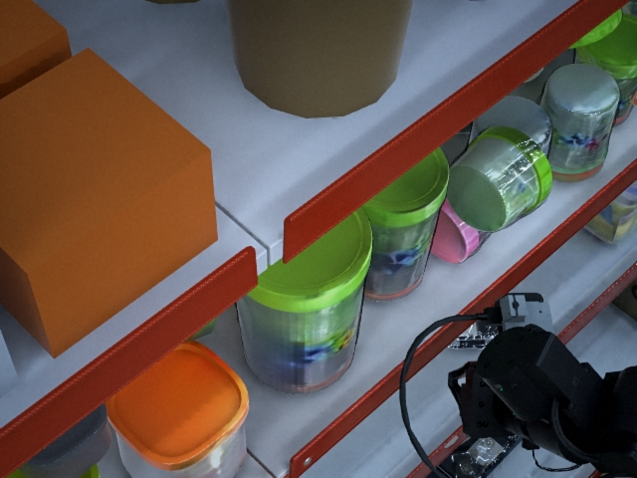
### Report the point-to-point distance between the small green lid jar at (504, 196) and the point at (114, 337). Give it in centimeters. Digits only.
46.9

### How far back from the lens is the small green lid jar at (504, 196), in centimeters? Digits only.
107.2

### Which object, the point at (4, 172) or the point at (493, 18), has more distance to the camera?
point at (493, 18)

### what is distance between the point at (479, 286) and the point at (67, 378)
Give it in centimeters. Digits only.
57.5

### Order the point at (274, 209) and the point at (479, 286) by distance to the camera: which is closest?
point at (274, 209)

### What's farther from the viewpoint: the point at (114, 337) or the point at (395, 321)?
point at (395, 321)

